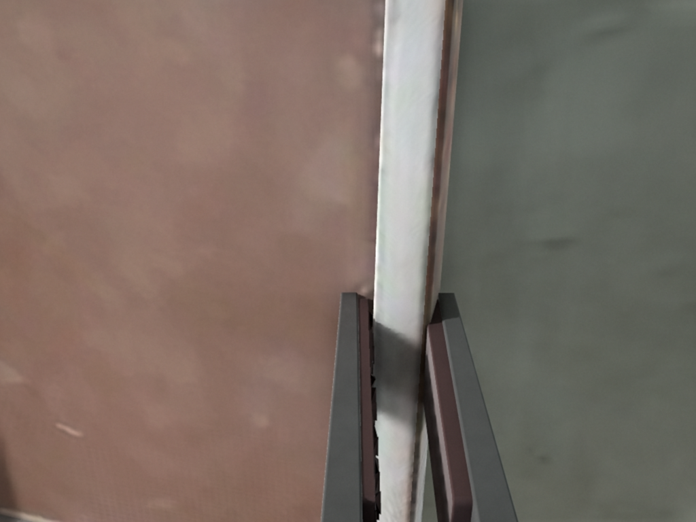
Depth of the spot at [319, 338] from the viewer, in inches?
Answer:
I'd estimate 6.8 inches.
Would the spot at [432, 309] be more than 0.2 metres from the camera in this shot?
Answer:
No.
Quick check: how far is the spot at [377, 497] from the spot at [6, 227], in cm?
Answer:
~11.1 centimetres
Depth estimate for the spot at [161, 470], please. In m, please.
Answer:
It's about 0.205 metres away.
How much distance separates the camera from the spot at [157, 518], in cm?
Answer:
I'd say 21.5 centimetres.
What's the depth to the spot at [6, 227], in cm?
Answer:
About 17.9 centimetres.
